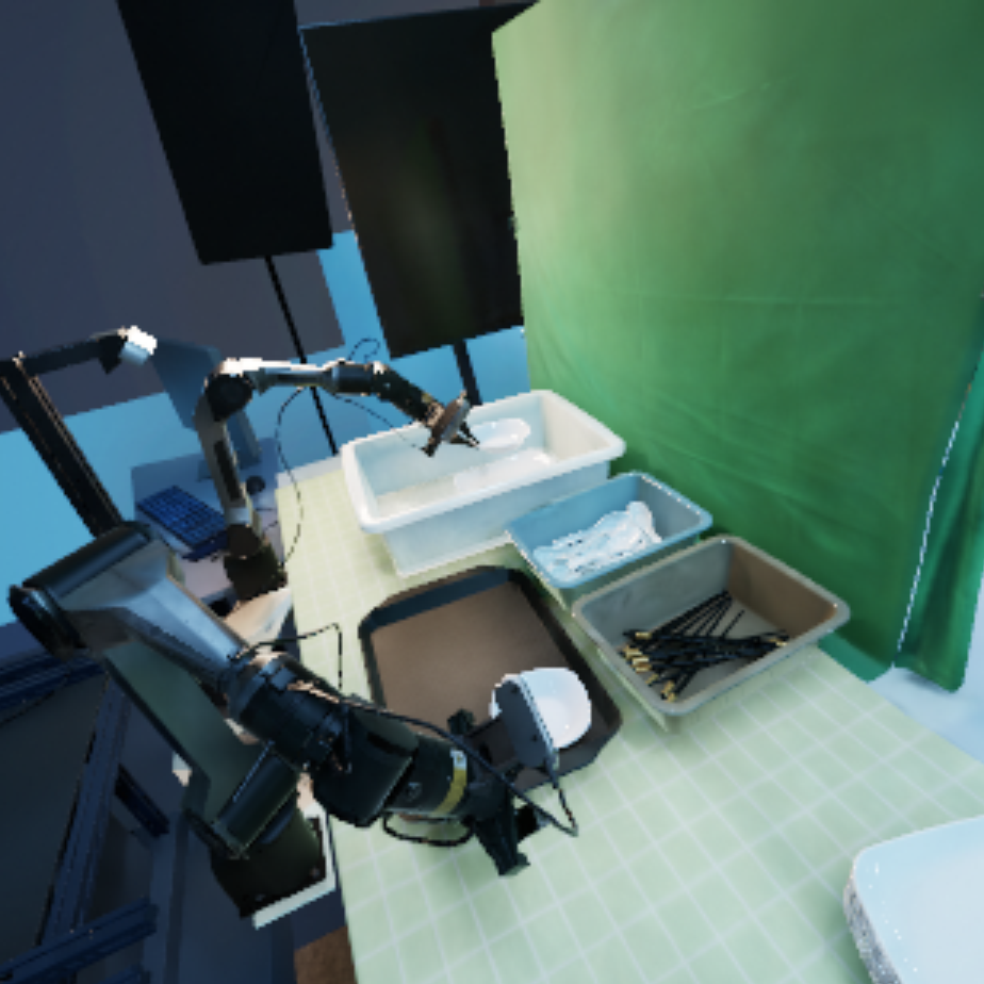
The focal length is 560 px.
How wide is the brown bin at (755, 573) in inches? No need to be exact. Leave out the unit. 9
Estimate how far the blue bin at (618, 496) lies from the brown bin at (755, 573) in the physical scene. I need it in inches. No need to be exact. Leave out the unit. 12
